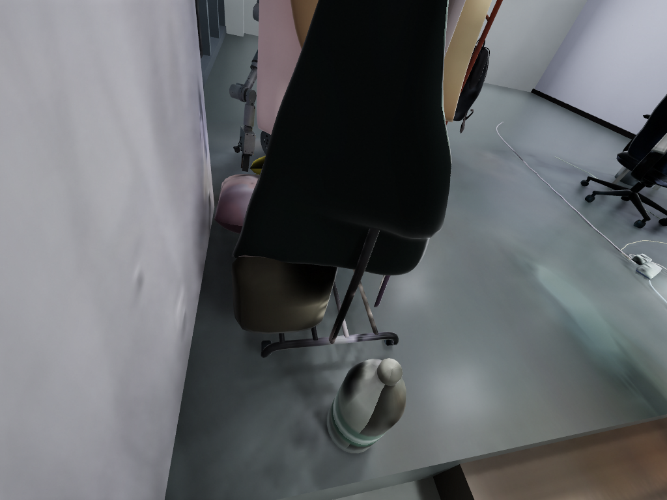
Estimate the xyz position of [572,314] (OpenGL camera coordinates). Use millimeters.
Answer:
(1121, -300, -1351)

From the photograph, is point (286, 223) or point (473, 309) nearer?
point (286, 223)

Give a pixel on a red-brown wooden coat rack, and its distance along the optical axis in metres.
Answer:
[491, 17], 1.731 metres

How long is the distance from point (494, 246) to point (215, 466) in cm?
161.7

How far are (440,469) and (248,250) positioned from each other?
2.962 ft

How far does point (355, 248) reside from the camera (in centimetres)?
63.7

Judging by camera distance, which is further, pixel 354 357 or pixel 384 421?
pixel 354 357

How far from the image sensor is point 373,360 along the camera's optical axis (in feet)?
2.235

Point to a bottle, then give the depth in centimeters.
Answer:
[374, 407], 60.2 centimeters

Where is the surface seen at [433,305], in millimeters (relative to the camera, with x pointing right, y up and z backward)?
(422, -233, -1219)

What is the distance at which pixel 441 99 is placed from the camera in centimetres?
32.5

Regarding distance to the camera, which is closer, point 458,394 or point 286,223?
point 286,223

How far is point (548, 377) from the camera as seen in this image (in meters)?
1.067

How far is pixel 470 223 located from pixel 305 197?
1506mm

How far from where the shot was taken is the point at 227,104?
7.884 feet

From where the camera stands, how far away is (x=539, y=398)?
998mm

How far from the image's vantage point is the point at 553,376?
1075 mm

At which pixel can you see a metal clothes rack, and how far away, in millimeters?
(354, 284), 682 millimeters

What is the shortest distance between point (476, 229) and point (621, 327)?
2.592 feet

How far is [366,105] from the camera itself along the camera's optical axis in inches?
15.45
